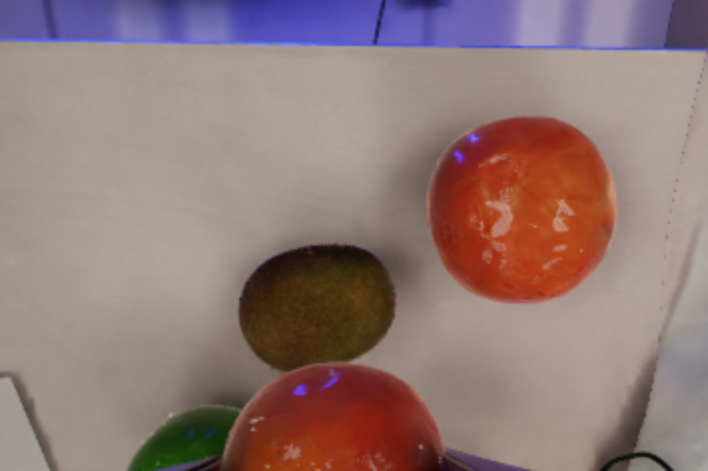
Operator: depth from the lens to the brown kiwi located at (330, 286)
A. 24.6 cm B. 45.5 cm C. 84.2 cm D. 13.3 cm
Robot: A. 24.6 cm
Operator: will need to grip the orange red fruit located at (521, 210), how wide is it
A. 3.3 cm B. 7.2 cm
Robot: B. 7.2 cm
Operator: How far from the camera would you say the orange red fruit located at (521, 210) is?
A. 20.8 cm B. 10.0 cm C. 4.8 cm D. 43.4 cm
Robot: A. 20.8 cm
